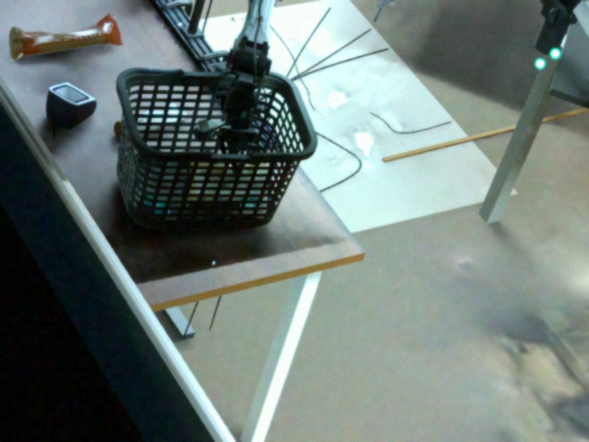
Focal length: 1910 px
1. closer to camera: the spot at <149, 43> or the dark grey plastic basket seen at <168, 181>?
the dark grey plastic basket seen at <168, 181>
2. What distance is the spot at <45, 141> from the camera at in metres? No need to be exact.
4.5 m
3. For this image, determine the depth of the spot at <125, 36>. Measure in metres. No need to be exact.
4.9 m
4. Straight-line distance, the dark grey plastic basket seen at <168, 181> to the spot at <167, 128> in metres? No need to be exact.
0.4 m
5. I want to know how far the spot at <116, 211> is from the camera. Measure in metres. No need to be exact.
4.4 m
6. How far away from the viewer does the spot at <102, 224> sit in metres? No need to be exact.
4.4 m
7. Is the spot at <180, 266> at less than 2.8 m from the camera? (Y/N)
N
